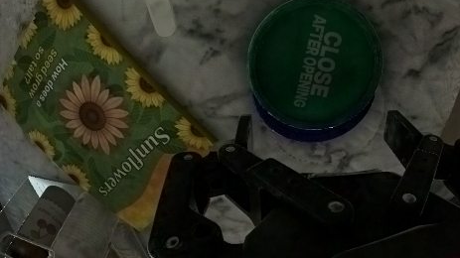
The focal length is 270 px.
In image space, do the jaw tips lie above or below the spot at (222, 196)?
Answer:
above
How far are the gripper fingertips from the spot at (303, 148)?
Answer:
4.2 centimeters
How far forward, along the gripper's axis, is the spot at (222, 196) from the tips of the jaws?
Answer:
2.4 centimeters
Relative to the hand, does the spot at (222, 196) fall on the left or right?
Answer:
left
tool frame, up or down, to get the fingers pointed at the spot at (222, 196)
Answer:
down
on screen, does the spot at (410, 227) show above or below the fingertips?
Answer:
below
